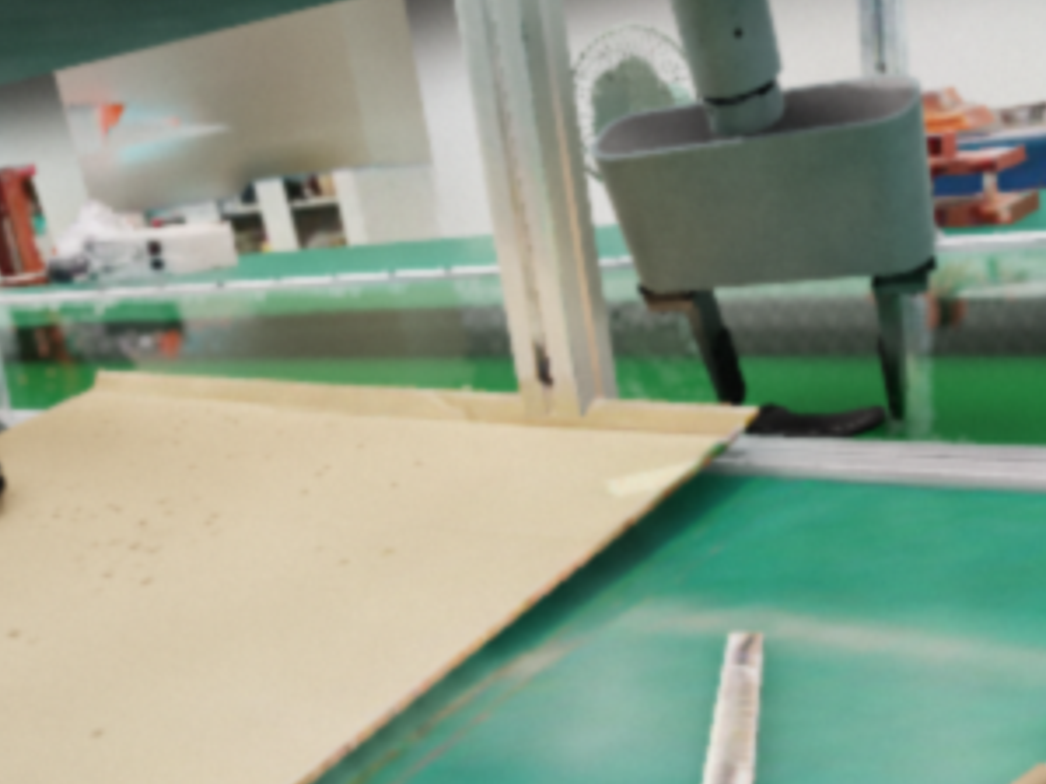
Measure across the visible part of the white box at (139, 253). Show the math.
Real size ≈ 29.4 cm
Edges: (84, 260), (234, 243)
Apparent size = sqrt((234 - 84)^2 + (260 - 243)^2) = 151 px
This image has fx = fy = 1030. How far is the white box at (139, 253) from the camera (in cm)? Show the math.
Depth = focal length * real size / apparent size = 1030 * 29.4 / 151 = 200.5 cm
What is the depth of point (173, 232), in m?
1.97
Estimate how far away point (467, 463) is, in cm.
53.4
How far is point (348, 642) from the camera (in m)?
0.38
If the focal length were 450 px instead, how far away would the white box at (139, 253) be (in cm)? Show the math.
Depth = focal length * real size / apparent size = 450 * 29.4 / 151 = 87.6 cm
